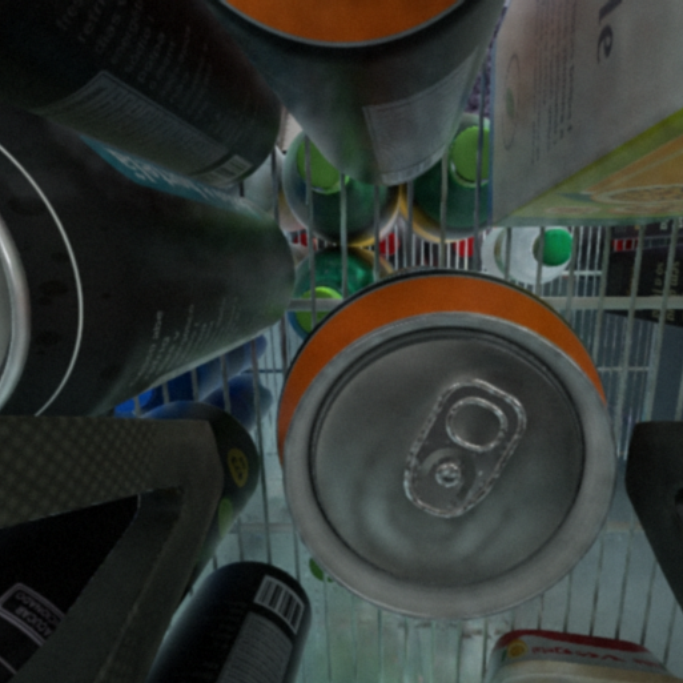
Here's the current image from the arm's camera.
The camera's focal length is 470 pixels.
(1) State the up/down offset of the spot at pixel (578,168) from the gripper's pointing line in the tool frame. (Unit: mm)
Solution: On the wrist cam picture, the spot at pixel (578,168) is away from where the fingers aim, vertically, by 53 mm up.
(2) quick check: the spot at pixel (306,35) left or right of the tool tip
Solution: Relative to the end effector, the spot at pixel (306,35) falls on the left.
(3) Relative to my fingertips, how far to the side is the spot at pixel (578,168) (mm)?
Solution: For the fingers to line up with the spot at pixel (578,168), the hand should shift 33 mm right.
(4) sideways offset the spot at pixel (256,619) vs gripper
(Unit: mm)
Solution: To be in line with the spot at pixel (256,619), the fingertips should slide 72 mm left.
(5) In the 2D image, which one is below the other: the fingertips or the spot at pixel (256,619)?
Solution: In the 2D image, the spot at pixel (256,619) is below the fingertips.
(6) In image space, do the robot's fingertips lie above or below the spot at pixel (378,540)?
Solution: The robot's fingertips appear above the spot at pixel (378,540) in the photo.
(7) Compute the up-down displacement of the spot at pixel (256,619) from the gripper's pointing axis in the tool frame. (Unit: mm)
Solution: In the gripper's own frame, the spot at pixel (256,619)'s up/down displacement from the approach line is 127 mm down.
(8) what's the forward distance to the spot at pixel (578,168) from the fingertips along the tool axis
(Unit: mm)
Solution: Looking down the gripper's axis, the fingertips are behind the spot at pixel (578,168) by 30 mm.
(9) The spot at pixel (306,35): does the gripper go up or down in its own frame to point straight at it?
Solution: In the end effector's frame, the vertical direction toward the spot at pixel (306,35) is up.
